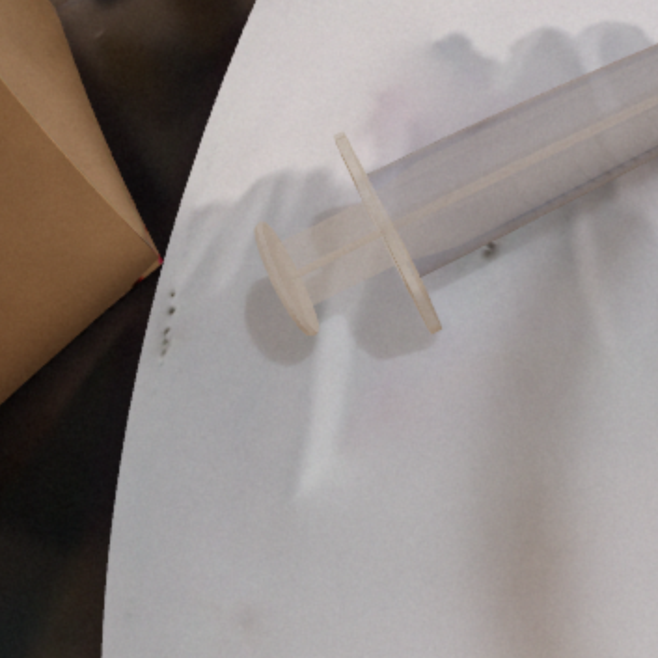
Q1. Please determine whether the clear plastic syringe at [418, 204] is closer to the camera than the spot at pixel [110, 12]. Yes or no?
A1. yes

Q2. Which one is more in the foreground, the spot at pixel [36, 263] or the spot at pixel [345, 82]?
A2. the spot at pixel [36, 263]

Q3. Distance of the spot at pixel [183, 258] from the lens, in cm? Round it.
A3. 11 centimeters

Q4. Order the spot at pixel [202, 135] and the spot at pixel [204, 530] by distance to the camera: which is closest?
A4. the spot at pixel [204, 530]

